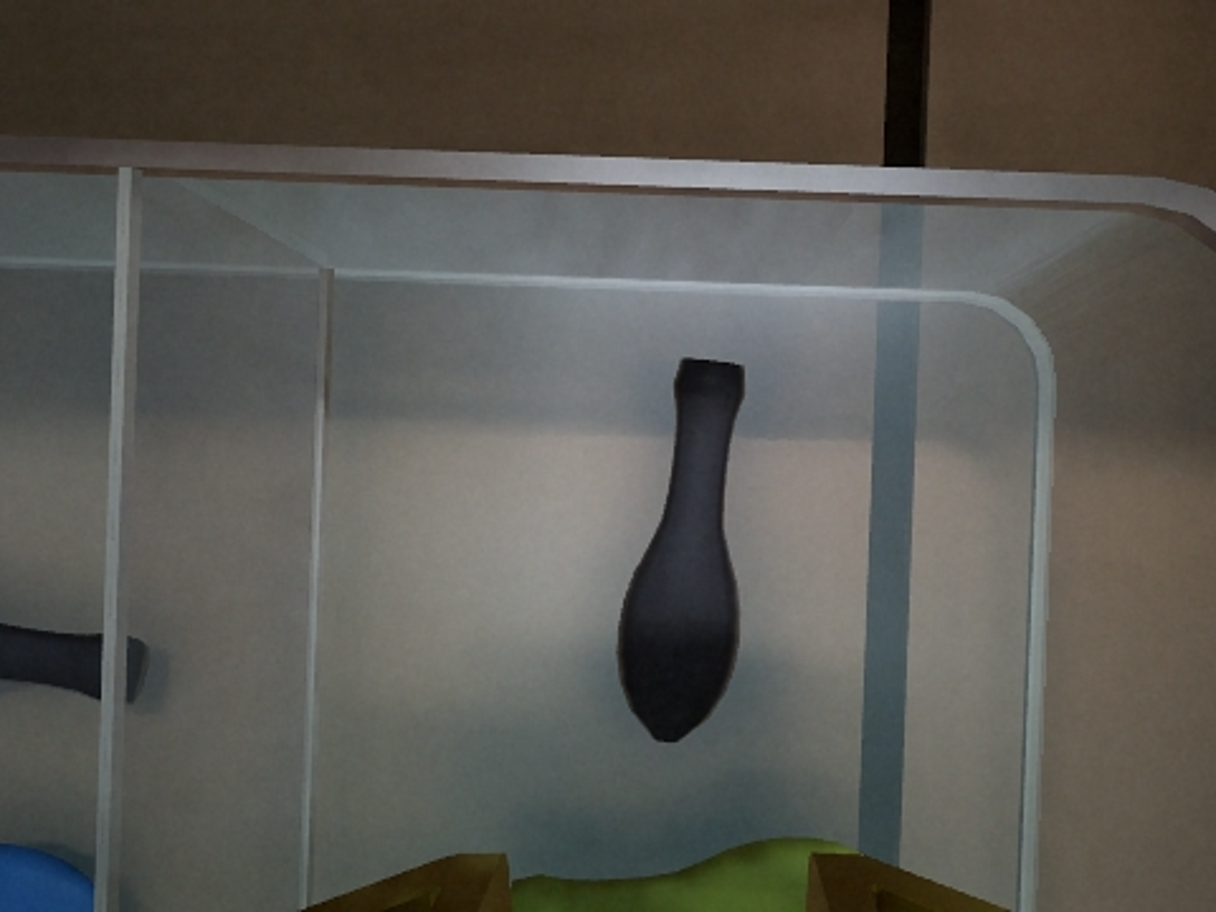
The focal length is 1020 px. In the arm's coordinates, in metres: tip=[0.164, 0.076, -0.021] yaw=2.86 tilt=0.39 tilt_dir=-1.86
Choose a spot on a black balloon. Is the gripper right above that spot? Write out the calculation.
Black balloon: pixel (680, 594)
Where the gripper would land: (665, 756)
Gap right in the picture ≈ 0.002 m
Gap up in the picture ≈ 0.021 m
Picture right, in the arm's axes = (cos(yaw), sin(yaw)) = (cos(2.86), sin(2.86)) = (-0.961, 0.278)
Picture up, in the arm's axes = (-sin(yaw), cos(yaw)) = (-0.278, -0.961)
Move = gap right * picture right + gap up * picture up = 0.002 * (-0.961, 0.278) + 0.021 * (-0.278, -0.961) = (-0.008, -0.020) m
Target = tip + move = (0.164, 0.076) + (-0.008, -0.020) = (0.156, 0.056) m
Distance to move = sqrt((-0.008)^2 + (-0.020)^2) = 0.022 m
Lined up (within 0.02 m)? 0.022 >= 0.02, so no
